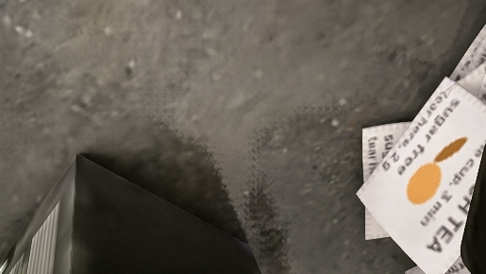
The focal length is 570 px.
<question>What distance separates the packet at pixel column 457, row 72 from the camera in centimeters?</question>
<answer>21.8 centimeters</answer>
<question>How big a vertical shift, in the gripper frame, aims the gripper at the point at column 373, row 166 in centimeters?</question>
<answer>6.4 centimeters down</answer>
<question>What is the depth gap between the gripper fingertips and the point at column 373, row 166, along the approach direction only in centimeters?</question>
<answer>11.8 centimeters</answer>
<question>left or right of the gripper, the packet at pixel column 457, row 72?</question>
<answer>right</answer>
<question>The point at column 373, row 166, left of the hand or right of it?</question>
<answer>right</answer>
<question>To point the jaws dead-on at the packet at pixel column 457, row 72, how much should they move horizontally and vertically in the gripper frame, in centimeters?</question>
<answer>10.9 centimeters right, 2.5 centimeters down</answer>
